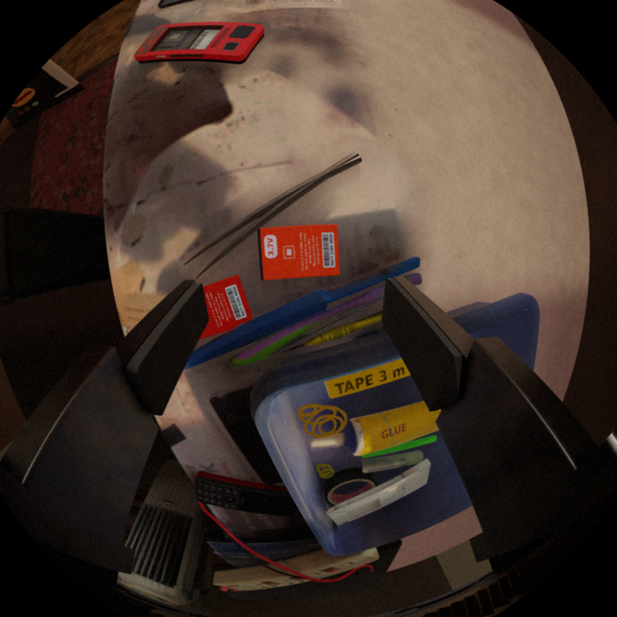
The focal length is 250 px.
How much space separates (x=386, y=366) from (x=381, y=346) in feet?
0.119

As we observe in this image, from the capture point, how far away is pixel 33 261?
0.226 m

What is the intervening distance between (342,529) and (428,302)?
28.6cm

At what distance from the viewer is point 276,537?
211mm

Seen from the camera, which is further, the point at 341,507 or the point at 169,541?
the point at 169,541

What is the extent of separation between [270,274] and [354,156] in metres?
0.099

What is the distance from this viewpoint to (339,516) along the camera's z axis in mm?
191

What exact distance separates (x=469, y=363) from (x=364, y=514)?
0.907 feet

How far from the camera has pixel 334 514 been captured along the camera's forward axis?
0.610 feet

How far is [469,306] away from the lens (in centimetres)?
16.9

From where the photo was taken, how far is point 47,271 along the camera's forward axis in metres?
0.263

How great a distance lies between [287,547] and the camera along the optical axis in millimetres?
202

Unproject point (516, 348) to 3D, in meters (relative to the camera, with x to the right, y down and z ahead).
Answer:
(0.166, 0.032, 0.147)

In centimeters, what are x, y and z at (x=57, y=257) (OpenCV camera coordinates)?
(-47.3, -9.6, 28.8)

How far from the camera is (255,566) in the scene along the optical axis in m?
0.211

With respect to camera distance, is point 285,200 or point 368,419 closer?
point 285,200

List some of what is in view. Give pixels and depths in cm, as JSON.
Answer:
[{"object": "orange phone battery", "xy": [315, 244], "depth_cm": 15.6}, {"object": "keypad phone", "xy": [237, 491], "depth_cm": 19.0}]

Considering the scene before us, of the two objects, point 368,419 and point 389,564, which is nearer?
point 368,419
